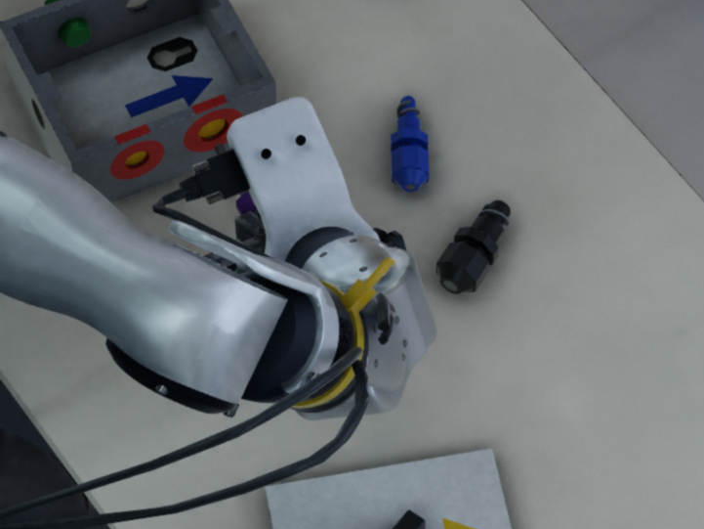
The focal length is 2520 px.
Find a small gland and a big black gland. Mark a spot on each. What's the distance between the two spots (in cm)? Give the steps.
Small gland: pixel (405, 164), depth ≈ 148.1 cm
Big black gland: pixel (479, 248), depth ≈ 145.7 cm
Gap across the image ≈ 6.7 cm
Depth gap = 148.1 - 145.7 = 2.4 cm
Total distance = sqrt(gap across the image^2 + depth gap^2) = sqrt(6.7^2 + 2.4^2) = 7.1 cm
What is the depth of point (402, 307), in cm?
126.7
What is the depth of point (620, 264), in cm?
148.2
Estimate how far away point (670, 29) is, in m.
1.567
